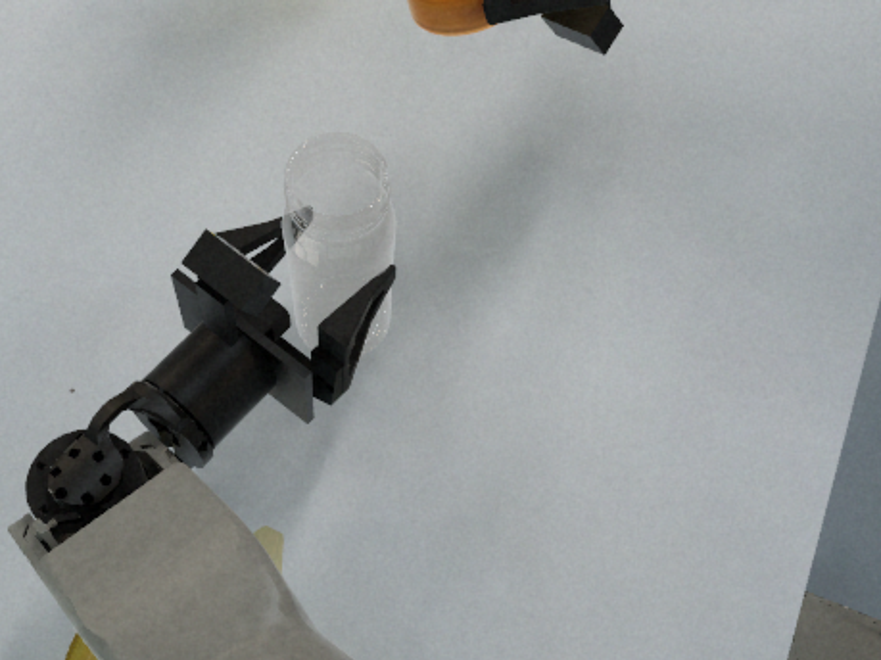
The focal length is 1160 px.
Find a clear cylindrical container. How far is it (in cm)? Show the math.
Location: (357, 242)
Edge pixels: (284, 240), (395, 240)
Apparent span = 395 - 284 = 111 px
Physical span: about 6.4 cm
Distance from the camera = focal length * physical span / apparent span = 1160 * 6.4 / 111 = 66.9 cm
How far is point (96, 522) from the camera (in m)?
0.583
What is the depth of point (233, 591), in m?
0.532
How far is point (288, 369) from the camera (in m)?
0.647
